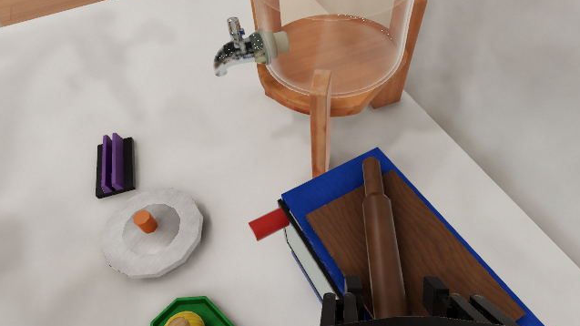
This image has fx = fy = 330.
- As seen in the photo, which lies farther from the camera: the holder or the case? Answer in a sentence.
- Measured from the camera, the farther of the holder and the case is the holder.
- As seen in the photo, which lies farther from the camera: the pestle or the lid at pixel (152, 219)? Answer in a sentence.
- Measured from the camera, the farther of the pestle and the lid at pixel (152, 219) is the lid.
- need width of the holder
No need to be exact. Answer in a sentence.
- Measured across, the holder comes to 2 inches.
